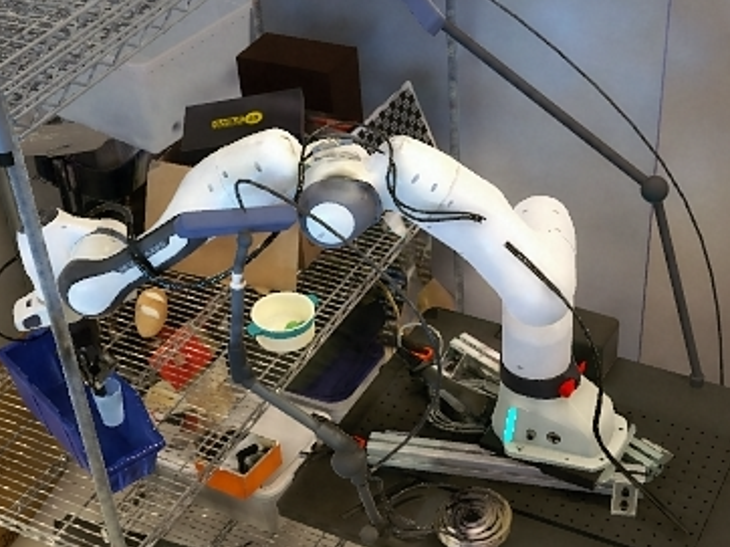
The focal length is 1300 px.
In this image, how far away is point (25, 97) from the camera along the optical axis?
1655 millimetres

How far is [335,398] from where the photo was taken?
117.18 inches

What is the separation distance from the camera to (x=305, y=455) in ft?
7.309

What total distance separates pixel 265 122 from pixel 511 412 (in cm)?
94.7

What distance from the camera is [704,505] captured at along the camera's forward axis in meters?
2.088

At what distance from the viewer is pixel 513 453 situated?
6.954 ft

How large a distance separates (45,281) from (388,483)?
713 mm

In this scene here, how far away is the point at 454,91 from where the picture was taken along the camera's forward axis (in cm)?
290.9

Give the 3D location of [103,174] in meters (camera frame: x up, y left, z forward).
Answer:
(0.234, 0.619, 3.085)

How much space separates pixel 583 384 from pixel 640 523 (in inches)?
9.38

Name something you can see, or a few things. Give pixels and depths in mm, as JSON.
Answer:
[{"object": "bread loaf", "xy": [146, 313], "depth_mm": 2589}]

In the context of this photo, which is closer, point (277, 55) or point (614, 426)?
point (614, 426)

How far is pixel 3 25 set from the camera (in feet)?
5.915

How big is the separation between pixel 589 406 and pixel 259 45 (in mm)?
1273

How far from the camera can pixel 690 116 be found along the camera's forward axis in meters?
2.797

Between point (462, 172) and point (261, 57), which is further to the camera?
point (261, 57)

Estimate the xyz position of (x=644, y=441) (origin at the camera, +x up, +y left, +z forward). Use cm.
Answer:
(-27.8, -46.3, 215.7)

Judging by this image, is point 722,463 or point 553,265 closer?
point 553,265
